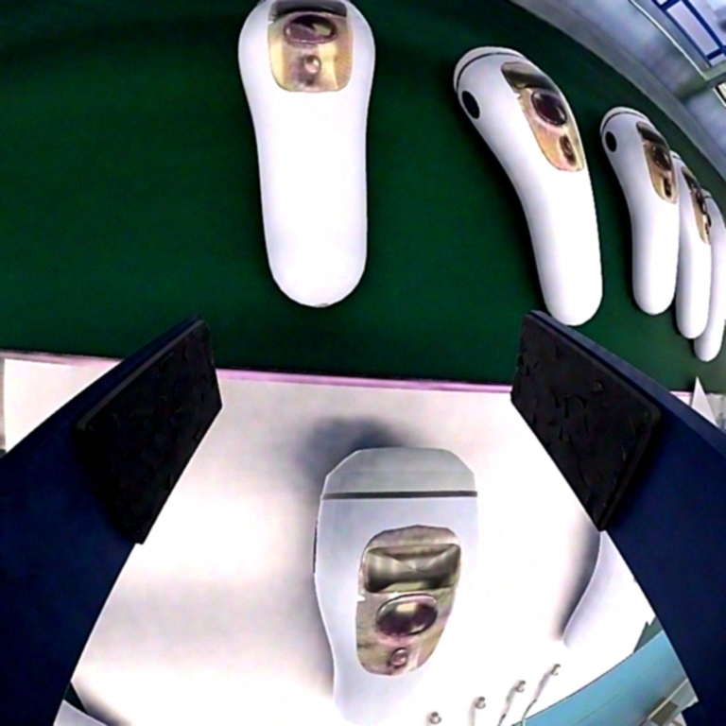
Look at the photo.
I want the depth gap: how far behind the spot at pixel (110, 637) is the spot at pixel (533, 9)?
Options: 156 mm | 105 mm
105 mm
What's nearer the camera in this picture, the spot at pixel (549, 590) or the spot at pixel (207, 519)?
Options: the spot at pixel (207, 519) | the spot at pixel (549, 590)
the spot at pixel (207, 519)
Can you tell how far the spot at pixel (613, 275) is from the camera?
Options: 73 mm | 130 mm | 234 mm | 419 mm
234 mm
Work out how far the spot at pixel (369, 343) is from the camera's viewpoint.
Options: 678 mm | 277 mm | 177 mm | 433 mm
177 mm
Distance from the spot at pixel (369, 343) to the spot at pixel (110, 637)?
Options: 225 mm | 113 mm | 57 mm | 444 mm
225 mm
